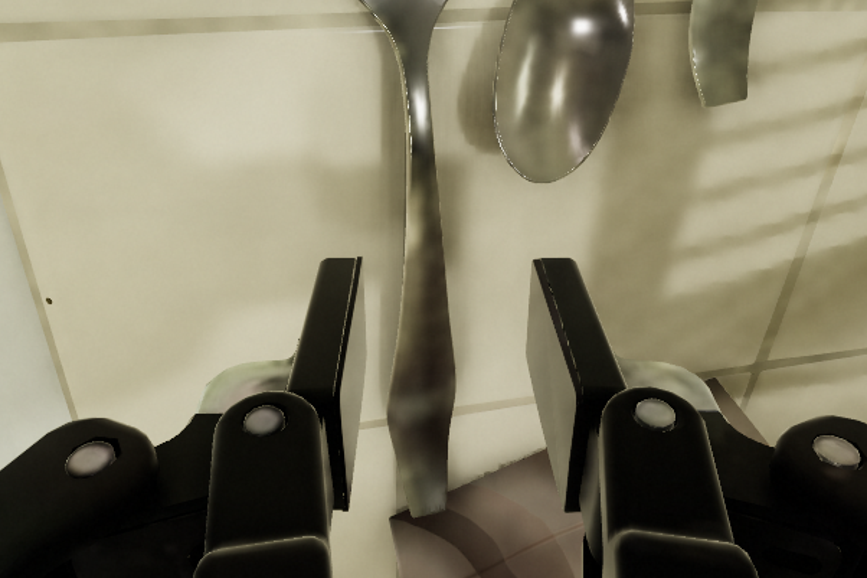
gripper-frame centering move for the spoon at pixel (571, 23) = Right 26 mm, up 39 mm
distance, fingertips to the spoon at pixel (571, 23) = 64 mm
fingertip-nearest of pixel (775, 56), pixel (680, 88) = Pixel (680, 88)
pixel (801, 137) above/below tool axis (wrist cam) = Up 7 mm
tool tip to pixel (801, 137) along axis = 63 mm
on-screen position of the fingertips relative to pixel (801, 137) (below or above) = Below
